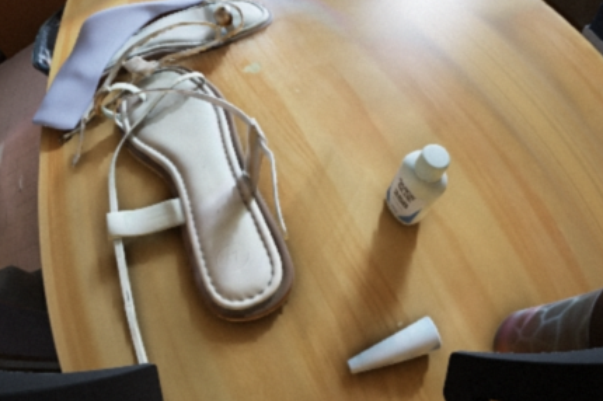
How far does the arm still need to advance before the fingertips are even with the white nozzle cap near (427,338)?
Estimated 3.7 in.

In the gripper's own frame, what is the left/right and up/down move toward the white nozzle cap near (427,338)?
To center the white nozzle cap near (427,338) on the tool axis, the gripper moves 3.0 in to the right and 1.4 in down.

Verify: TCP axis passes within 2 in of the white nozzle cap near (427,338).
no

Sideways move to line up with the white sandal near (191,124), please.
3.3 in to the left, more or less.

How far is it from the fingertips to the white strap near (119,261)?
Roughly 7.0 in.

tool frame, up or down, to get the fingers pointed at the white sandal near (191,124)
In the gripper frame, the vertical direction toward the white sandal near (191,124) is up.

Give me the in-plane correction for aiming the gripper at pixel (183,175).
Go 3.3 in to the left and 2.5 in up.

